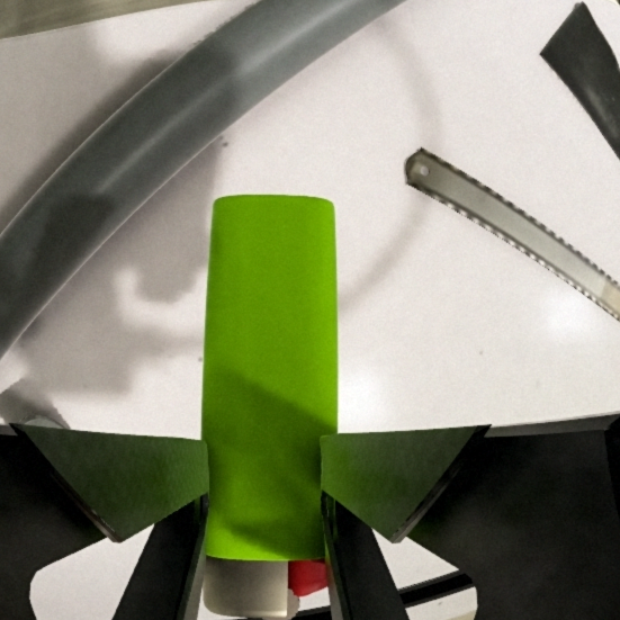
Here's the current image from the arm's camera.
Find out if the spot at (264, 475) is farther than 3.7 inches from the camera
no
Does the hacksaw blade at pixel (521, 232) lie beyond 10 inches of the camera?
no
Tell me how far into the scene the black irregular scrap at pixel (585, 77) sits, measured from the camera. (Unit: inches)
7.1 inches
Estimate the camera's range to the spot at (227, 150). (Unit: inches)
6.3 inches
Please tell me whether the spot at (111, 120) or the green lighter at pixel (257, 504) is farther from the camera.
the spot at (111, 120)
